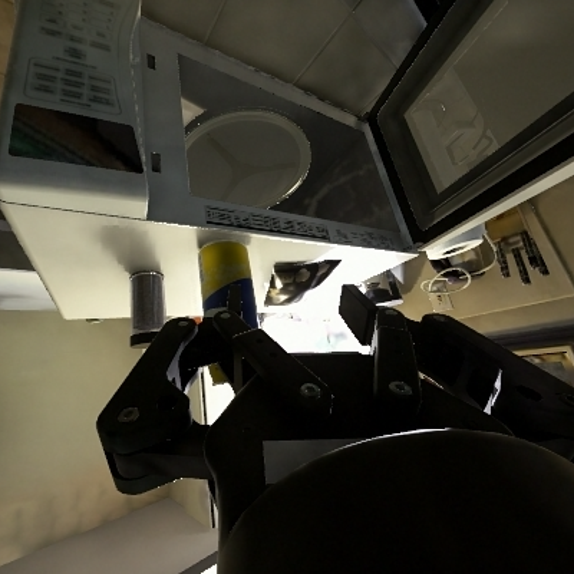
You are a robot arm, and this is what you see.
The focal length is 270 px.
How far ahead of your fingertips is the small jar seen at (144, 292), counting only the way the gripper faces? Use cm.
13.8
How far ahead of your fingertips is pixel (75, 101), counting only the way the gripper faces? Use cm.
9.8
How far ahead of your fingertips is pixel (165, 251), counting only the way the gripper faces? Use cm.
13.3
How far ahead of your fingertips is pixel (178, 93), counting only the way the gripper faces? Use cm.
22.2
how much sideways and how much vertical for the gripper to target pixel (178, 93)
Use cm.
left by 10.3; up by 15.9
Work out whether, in its camera frame, the gripper shifts up or down to point straight at pixel (75, 101).
up
Does the small jar seen at (144, 292) appear on the left or right relative to the tool tip?
left
